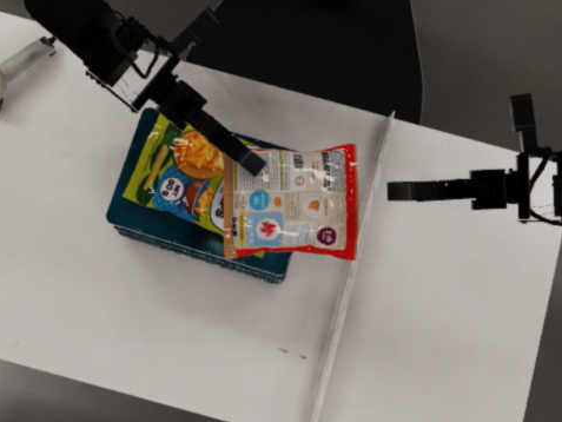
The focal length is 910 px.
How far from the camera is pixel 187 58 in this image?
2.140m

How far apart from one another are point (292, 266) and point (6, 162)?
54.5 centimetres

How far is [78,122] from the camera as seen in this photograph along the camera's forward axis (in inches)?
64.64

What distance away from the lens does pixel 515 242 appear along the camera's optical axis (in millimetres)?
1636

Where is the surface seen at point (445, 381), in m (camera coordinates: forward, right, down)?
(1.586, 0.288, 0.297)

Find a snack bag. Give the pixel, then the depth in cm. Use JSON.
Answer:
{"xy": [312, 188], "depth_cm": 129.4}

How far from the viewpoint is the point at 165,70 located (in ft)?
4.087

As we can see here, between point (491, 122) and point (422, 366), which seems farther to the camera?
point (491, 122)

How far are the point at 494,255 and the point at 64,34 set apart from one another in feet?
2.821

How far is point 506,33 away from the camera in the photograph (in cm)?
250.9

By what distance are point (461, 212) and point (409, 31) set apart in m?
0.680

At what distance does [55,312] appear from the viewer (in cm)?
157.8

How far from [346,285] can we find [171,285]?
308 mm

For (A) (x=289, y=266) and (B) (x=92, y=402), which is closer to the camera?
(A) (x=289, y=266)

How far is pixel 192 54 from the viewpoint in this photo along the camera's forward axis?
2138 mm

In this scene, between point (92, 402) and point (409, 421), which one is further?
point (92, 402)

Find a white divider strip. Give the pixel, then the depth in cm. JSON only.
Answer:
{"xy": [364, 224], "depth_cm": 158.3}

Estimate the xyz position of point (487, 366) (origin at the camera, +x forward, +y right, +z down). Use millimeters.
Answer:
(1594, 362, 272)

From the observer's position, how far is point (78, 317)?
157.8cm
